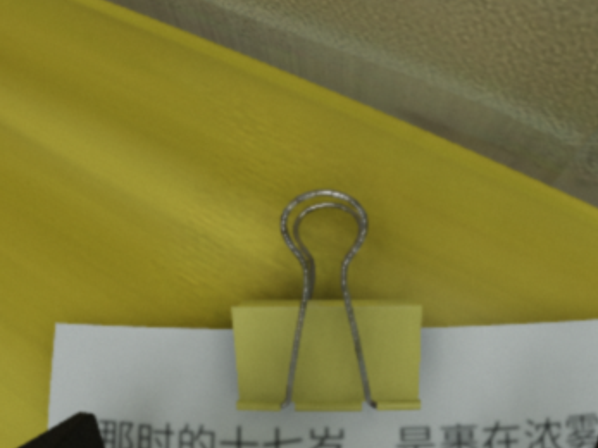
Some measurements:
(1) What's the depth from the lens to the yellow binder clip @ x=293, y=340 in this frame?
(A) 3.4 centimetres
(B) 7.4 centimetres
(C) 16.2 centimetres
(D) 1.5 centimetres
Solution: (C) 16.2 centimetres
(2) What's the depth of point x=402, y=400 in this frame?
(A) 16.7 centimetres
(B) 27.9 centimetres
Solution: (A) 16.7 centimetres
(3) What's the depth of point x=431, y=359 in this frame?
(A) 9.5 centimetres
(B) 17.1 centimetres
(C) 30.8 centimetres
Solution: (B) 17.1 centimetres
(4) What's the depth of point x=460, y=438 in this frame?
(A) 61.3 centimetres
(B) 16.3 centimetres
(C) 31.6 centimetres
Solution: (B) 16.3 centimetres
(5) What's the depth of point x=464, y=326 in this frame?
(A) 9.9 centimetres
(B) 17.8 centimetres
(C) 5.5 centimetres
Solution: (B) 17.8 centimetres
